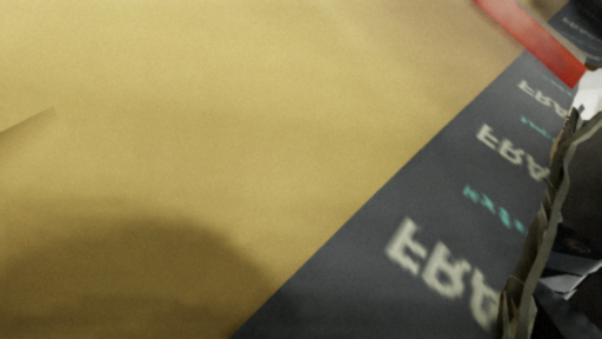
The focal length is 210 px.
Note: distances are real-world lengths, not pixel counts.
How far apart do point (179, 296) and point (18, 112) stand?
2.3 centimetres

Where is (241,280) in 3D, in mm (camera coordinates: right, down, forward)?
(-5, 10, 19)

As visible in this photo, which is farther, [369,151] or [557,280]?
[557,280]

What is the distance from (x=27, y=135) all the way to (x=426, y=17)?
0.264 feet

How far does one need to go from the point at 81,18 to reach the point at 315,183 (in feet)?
0.116

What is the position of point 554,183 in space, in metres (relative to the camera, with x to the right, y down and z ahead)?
(0.048, 0.003, 0.040)

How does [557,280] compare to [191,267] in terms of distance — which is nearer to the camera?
[191,267]

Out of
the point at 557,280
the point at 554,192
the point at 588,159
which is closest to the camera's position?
the point at 554,192

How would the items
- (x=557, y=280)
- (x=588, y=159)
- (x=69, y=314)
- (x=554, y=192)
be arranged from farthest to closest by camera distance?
(x=588, y=159) → (x=557, y=280) → (x=554, y=192) → (x=69, y=314)

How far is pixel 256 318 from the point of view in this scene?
1.7cm

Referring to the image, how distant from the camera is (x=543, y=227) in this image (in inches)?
1.27

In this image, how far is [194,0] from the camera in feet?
0.111

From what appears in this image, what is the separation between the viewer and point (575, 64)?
7.6 cm

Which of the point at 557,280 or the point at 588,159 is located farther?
the point at 588,159

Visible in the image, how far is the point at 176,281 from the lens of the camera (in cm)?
1.7

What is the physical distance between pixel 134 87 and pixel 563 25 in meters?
0.202

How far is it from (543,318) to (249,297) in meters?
0.045

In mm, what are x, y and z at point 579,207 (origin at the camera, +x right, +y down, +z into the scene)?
(287, 39, 216)

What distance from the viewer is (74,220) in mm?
17

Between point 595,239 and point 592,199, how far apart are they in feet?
0.194

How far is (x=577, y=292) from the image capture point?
163 mm

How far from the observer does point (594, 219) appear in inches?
7.98

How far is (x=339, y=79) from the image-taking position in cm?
3.6
